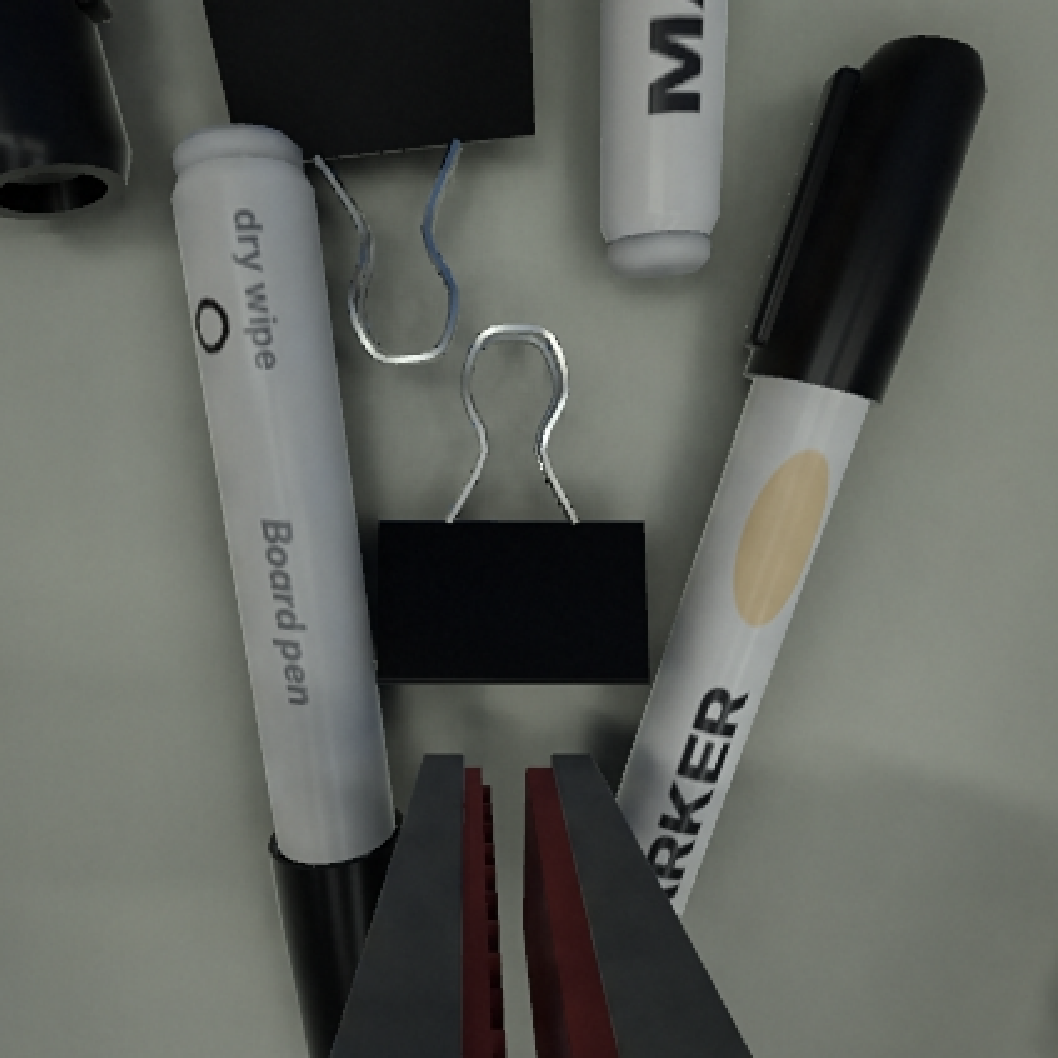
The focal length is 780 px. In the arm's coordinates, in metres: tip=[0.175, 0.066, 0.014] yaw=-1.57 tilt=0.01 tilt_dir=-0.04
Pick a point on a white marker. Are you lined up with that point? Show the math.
White marker: pixel (674, 98)
Where the gripper would land: (498, 756)
Gap right in the image ≈ 0.018 m
Gap up in the image ≈ 0.082 m
Image right, in the arm's axes = (cos(yaw), sin(yaw)) = (cos(-1.57), sin(-1.57)) = (0.001, -1.000)
Image up, in the arm's axes = (-sin(yaw), cos(yaw)) = (1.000, 0.001)
Move = gap right × image right + gap up × image up = 0.018 × (0.001, -1.000) + 0.082 × (1.000, 0.001) = (0.082, -0.018) m
Target = tip + move = (0.175, 0.066) + (0.082, -0.018) = (0.257, 0.048) m
Length of the move = √(0.082² + (-0.018)²) = 0.084 m
Lined up (within 0.02 m)? 0.084 ≥ 0.02, so no
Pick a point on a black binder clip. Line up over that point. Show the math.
Black binder clip: pixel (523, 634)
Where the gripper would land: (498, 756)
Gap right in the image ≈ 0.003 m
Gap up in the image ≈ 0.023 m
Image right, in the arm's axes = (cos(yaw), sin(yaw)) = (cos(-1.57), sin(-1.57)) = (0.001, -1.000)
Image up, in the arm's axes = (-sin(yaw), cos(yaw)) = (1.000, 0.001)
Move = gap right × image right + gap up × image up = 0.003 × (0.001, -1.000) + 0.023 × (1.000, 0.001) = (0.023, -0.003) m
Target = tip + move = (0.175, 0.066) + (0.023, -0.003) = (0.198, 0.063) m
Length of the move = √(0.023² + (-0.003)²) = 0.023 m
Already lined up (within 0.02 m)? 0.023 ≥ 0.02, so no
